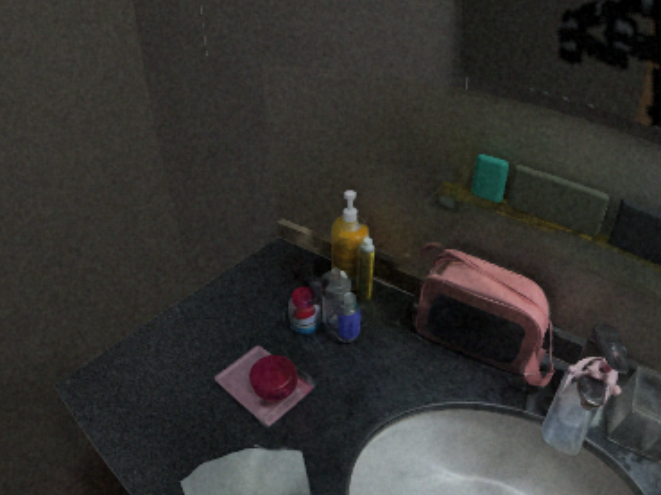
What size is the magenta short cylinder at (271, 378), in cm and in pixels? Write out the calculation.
True size ~ 7.2 cm
Endpoints: (249, 378), (296, 378)
Size in the image = 296 - 249 = 47 px
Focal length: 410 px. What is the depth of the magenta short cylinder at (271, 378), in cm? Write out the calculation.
Depth = focal length * true size / size in the image = 410 * 7.2 / 47 = 62.8 cm
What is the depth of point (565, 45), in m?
0.391
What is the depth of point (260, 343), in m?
0.693
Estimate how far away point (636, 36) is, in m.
0.319
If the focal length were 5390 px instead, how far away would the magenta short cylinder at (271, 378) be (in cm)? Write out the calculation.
Depth = focal length * true size / size in the image = 5390 * 7.2 / 47 = 825.7 cm
